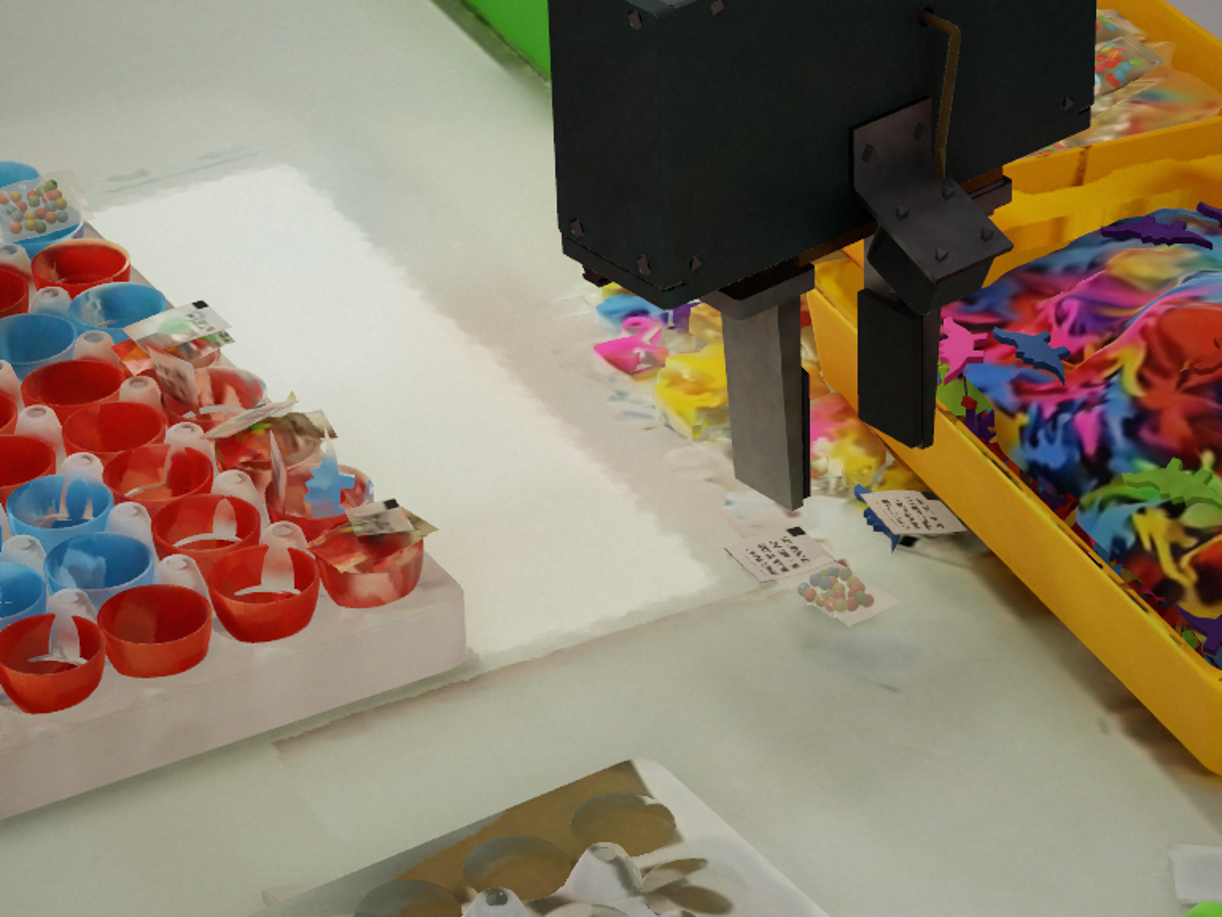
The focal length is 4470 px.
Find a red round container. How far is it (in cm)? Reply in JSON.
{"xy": [225, 387], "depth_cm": 130.1}
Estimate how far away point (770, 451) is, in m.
1.199
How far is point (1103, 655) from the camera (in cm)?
121.1
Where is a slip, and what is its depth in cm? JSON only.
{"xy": [390, 511], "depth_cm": 121.2}
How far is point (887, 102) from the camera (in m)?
1.149
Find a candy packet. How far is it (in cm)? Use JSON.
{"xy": [837, 593], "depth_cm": 123.6}
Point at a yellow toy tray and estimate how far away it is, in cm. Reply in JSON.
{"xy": [1146, 674], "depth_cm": 118.7}
